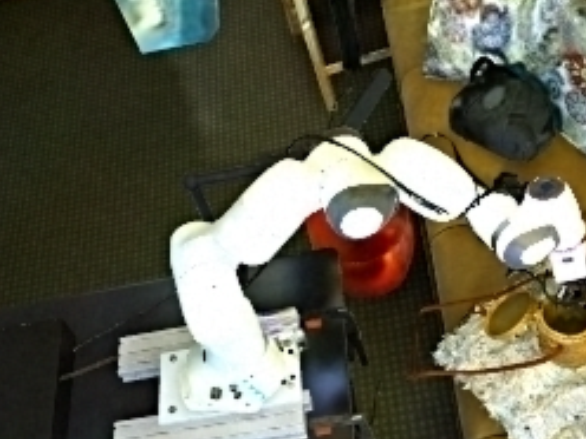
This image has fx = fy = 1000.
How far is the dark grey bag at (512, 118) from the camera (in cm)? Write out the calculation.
Real size ~ 26.5 cm
Opposite edges: (461, 89), (550, 140)
Size in pixels = sqrt((550 - 461)**2 + (140 - 89)**2) = 103 px
Distance = focal length * real size / size in pixels = 1000 * 26.5 / 103 = 257.3 cm
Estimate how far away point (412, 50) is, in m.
2.940
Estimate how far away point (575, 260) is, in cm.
189.9
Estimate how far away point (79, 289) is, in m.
3.322
